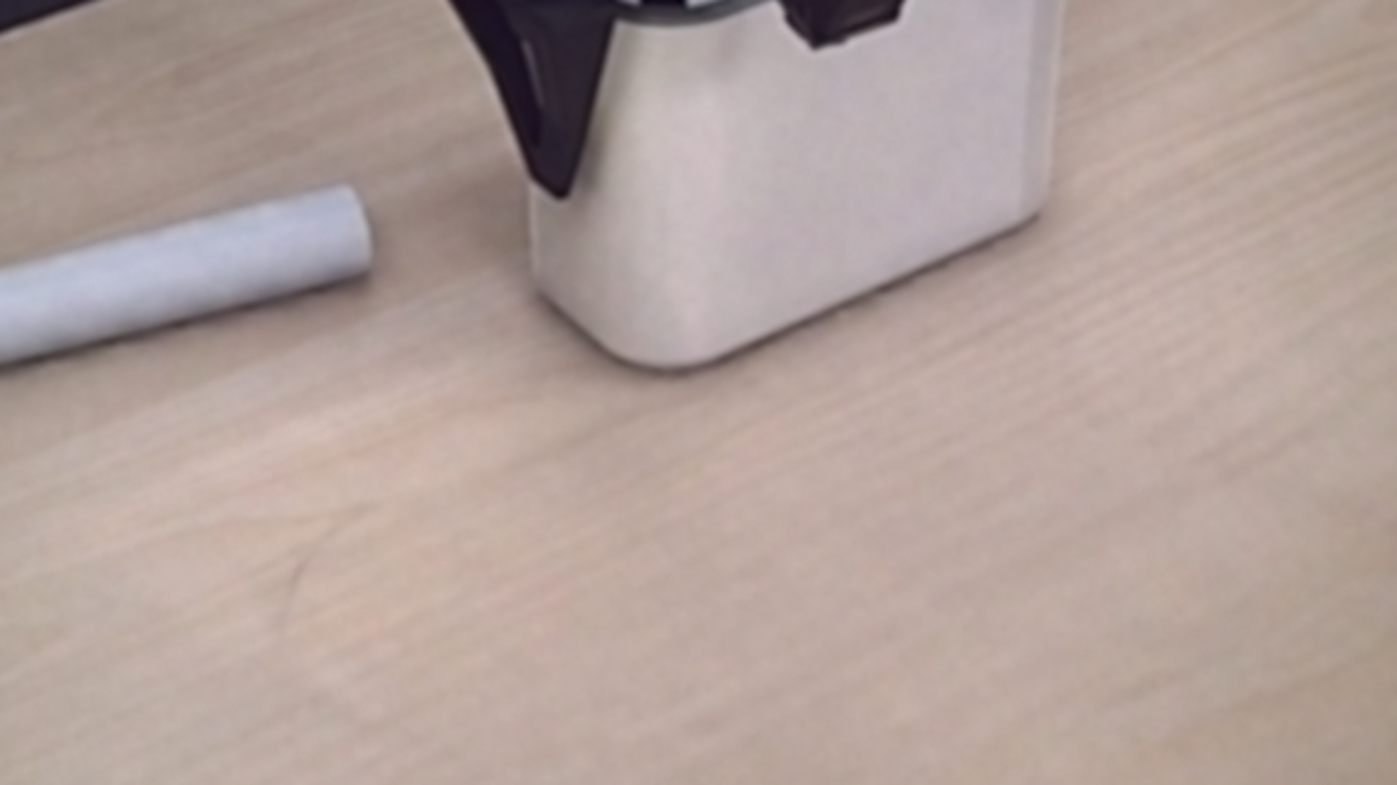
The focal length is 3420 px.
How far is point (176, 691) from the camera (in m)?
0.82
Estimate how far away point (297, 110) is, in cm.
101.3
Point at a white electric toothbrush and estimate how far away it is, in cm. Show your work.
Position in the image: (310, 244)
Edges: (26, 263), (48, 350)
Apparent size = √((48 - 26)² + (350 - 263)²) = 90 px
Physical size ≈ 2.4 cm
Distance = focal length · physical size / apparent size = 3420 · 2.4 / 90 = 91.2 cm
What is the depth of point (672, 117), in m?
0.85
